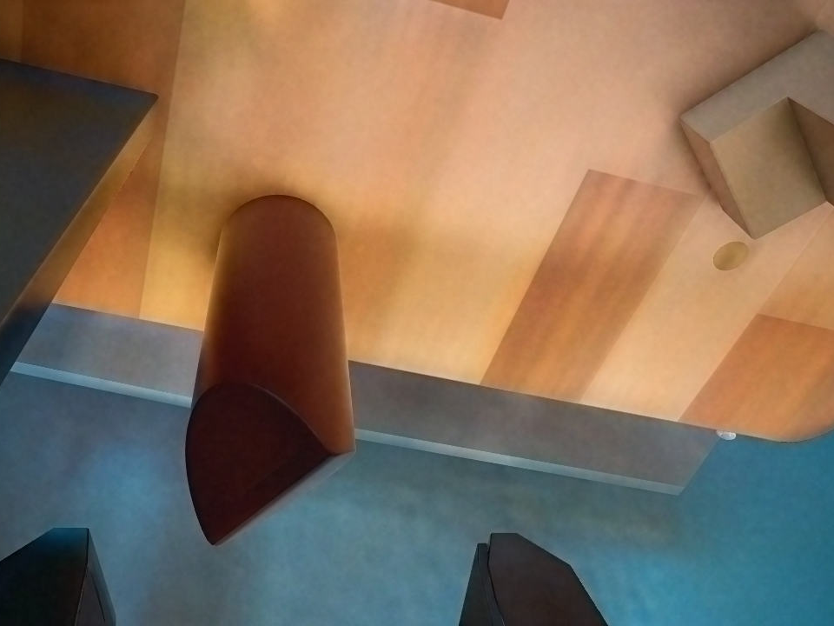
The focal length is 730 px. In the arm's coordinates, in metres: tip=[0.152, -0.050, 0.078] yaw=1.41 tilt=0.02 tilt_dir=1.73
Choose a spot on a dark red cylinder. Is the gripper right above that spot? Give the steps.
Dark red cylinder: at (287, 336)
Going straight down, the gripper lands at: (289, 498)
Error right in the image ≈ 0.000 m
Error up in the image ≈ 0.018 m
Image right, in the arm's axes = (cos(yaw), sin(yaw)) = (cos(1.41), sin(1.41)) = (0.160, 0.987)
Image up, in the arm's axes = (-sin(yaw), cos(yaw)) = (-0.987, 0.160)
Move = error right × image right + error up × image up = 0.000 × (0.160, 0.987) + 0.018 × (-0.987, 0.160) = (-0.018, 0.003) m
Goal = tip + move = (0.152, -0.050) + (-0.018, 0.003) = (0.134, -0.047) m
Distance to move = √((-0.018)² + 0.003²) = 0.018 m
Lined up (within 0.02 m)? 0.018 < 0.02, so yes
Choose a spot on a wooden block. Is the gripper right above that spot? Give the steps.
Wooden block: at (777, 174)
Going straight down, the gripper lands at: (289, 498)
Error right in the image ≈ 0.097 m
Error up in the image ≈ 0.029 m
Image right, in the arm's axes = (cos(yaw), sin(yaw)) = (cos(1.41), sin(1.41)) = (0.160, 0.987)
Image up, in the arm's axes = (-sin(yaw), cos(yaw)) = (-0.987, 0.160)
Move = error right × image right + error up × image up = 0.097 × (0.160, 0.987) + 0.029 × (-0.987, 0.160) = (-0.013, 0.100) m
Goal = tip + move = (0.152, -0.050) + (-0.013, 0.100) = (0.139, 0.050) m
Distance to move = √((-0.013)² + 0.100²) = 0.101 m
Lined up (within 0.02 m)? 0.101 ≥ 0.02, so no
